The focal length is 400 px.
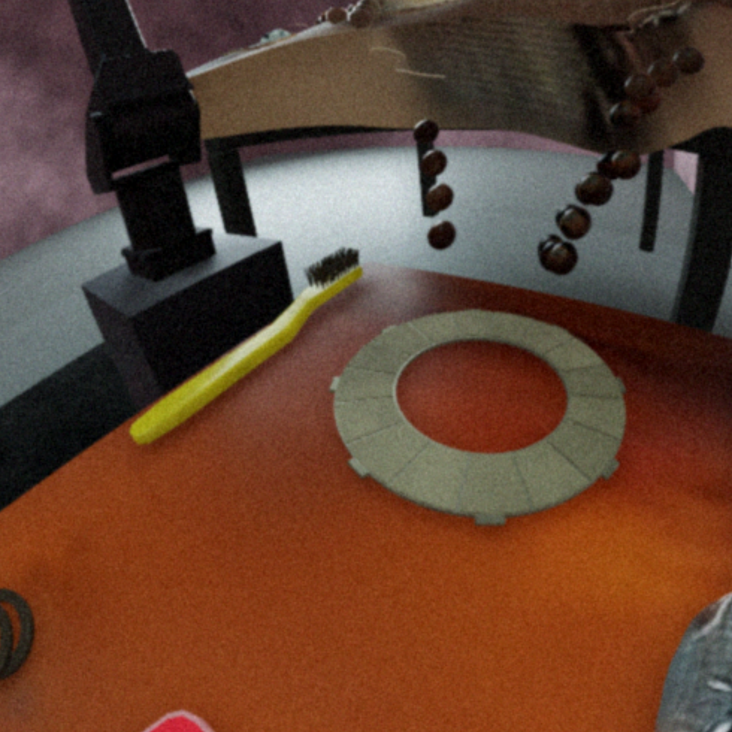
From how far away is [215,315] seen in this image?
282mm

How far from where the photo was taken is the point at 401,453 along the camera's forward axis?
0.384 feet

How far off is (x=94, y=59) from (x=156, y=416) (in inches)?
11.02

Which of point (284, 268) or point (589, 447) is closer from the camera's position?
point (589, 447)

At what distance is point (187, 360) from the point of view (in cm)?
27.3

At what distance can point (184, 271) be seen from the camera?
28.2 centimetres

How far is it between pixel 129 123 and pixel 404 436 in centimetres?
25.3

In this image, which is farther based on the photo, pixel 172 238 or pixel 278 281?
pixel 278 281

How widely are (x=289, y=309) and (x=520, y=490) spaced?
0.128 m

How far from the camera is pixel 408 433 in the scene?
0.123m

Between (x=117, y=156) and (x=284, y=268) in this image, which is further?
(x=284, y=268)

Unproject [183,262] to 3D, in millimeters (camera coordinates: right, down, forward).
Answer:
(-143, -80, 282)

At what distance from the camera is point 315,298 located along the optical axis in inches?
7.30

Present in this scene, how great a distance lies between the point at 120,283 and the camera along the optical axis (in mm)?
283

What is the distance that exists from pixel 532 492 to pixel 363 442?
5.2 centimetres

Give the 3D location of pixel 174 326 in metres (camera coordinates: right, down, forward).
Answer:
(-0.133, -0.026, 0.255)

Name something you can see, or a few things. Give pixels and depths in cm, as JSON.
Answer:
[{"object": "ring-shaped clutch plate", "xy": [447, 486], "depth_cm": 10.6}, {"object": "yellow toothbrush", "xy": [211, 380], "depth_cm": 14.7}]

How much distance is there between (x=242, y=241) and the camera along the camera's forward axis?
0.324m
